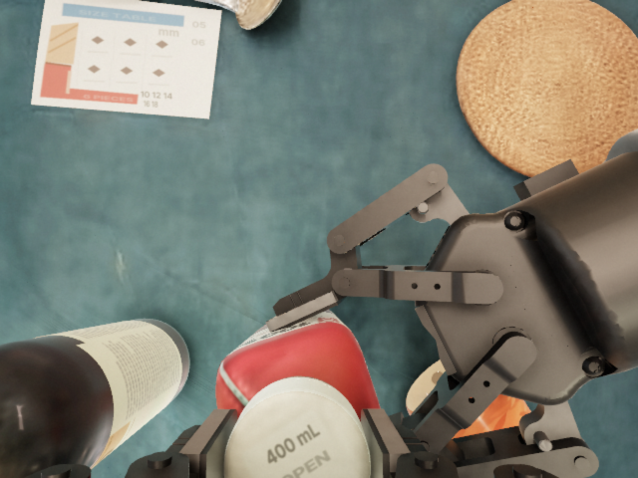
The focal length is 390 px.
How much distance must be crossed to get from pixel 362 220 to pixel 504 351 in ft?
0.25

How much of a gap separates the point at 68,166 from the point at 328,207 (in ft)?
0.68

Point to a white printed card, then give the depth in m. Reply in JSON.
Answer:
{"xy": [120, 72], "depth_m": 0.313}

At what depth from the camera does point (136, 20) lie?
318 mm

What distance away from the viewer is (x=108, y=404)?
6.55 inches

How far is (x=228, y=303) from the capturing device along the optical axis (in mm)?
295

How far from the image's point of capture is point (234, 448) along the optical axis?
0.11 m

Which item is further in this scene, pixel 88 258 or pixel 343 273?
pixel 88 258

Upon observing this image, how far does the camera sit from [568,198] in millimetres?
147

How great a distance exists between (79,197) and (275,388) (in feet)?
0.87

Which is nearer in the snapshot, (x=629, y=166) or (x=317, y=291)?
(x=629, y=166)

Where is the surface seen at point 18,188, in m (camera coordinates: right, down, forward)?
(-0.233, -0.039, 0.301)

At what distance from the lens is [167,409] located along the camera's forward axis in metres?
0.28

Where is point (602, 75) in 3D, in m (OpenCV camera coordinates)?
(0.224, -0.129, 0.317)

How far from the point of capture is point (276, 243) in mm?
301

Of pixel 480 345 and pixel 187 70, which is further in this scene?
pixel 187 70

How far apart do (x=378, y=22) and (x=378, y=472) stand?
0.33 metres

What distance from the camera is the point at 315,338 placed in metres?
0.15
